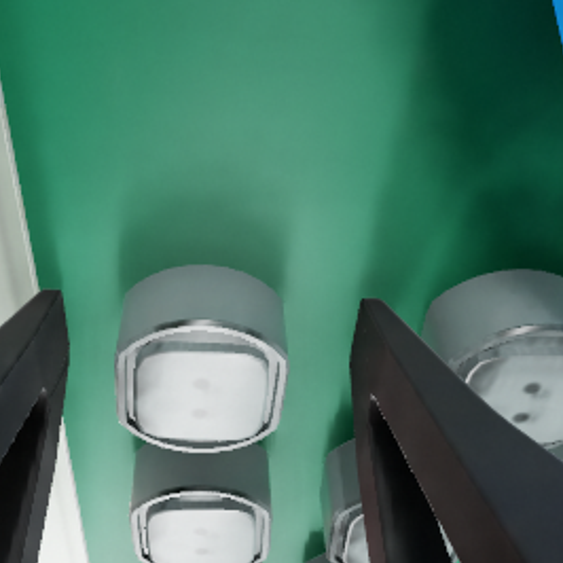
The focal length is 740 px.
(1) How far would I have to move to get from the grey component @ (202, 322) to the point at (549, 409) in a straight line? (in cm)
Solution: 5.2 cm
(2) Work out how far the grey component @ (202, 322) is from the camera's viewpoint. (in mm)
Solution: 96 mm
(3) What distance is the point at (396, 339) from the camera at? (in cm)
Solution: 9.7 cm
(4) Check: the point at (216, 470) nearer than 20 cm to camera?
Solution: yep
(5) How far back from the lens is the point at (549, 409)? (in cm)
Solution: 11.0 cm
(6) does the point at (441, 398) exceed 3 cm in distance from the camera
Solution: yep
